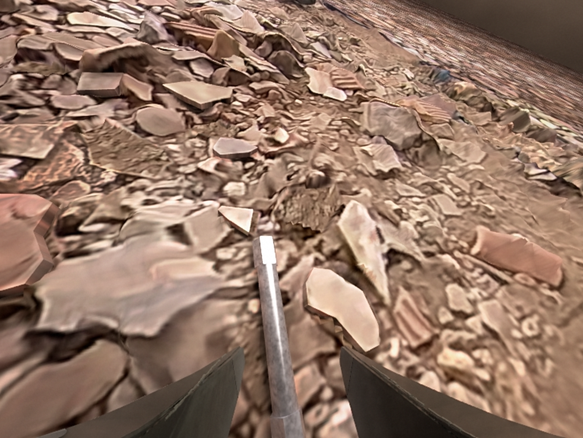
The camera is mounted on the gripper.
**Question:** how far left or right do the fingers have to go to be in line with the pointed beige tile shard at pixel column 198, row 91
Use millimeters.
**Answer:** 121 mm to the left.

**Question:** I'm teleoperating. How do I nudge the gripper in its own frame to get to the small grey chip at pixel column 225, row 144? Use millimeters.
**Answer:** 72 mm to the left; 101 mm up; 149 mm forward.

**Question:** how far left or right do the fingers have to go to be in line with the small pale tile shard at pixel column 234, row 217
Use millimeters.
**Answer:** 50 mm to the left.

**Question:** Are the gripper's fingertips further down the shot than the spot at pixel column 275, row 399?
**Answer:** No.

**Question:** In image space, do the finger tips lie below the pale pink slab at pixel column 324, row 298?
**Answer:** Yes.

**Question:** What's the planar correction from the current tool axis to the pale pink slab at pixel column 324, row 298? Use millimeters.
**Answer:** 25 mm to the right; 12 mm down.

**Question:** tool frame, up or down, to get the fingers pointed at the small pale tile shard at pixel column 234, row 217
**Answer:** Up.

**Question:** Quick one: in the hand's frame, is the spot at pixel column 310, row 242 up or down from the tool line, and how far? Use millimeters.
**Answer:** 13 mm up.

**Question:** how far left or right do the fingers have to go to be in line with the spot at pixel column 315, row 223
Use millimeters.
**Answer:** 24 mm to the right.

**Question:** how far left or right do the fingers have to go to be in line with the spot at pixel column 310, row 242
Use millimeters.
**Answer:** 18 mm to the right.

